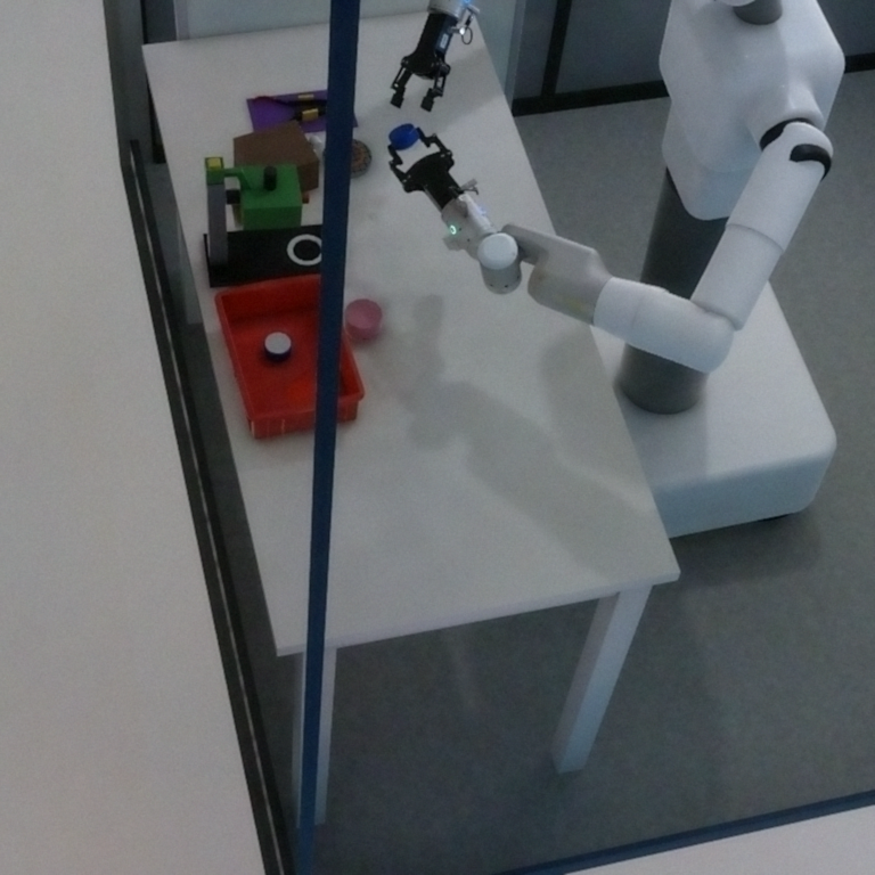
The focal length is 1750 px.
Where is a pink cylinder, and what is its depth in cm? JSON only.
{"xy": [360, 315], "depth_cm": 272.9}
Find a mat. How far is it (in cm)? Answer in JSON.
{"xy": [275, 112], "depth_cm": 299.5}
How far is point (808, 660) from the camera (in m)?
3.333
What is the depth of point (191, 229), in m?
2.843
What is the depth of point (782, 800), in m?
3.171
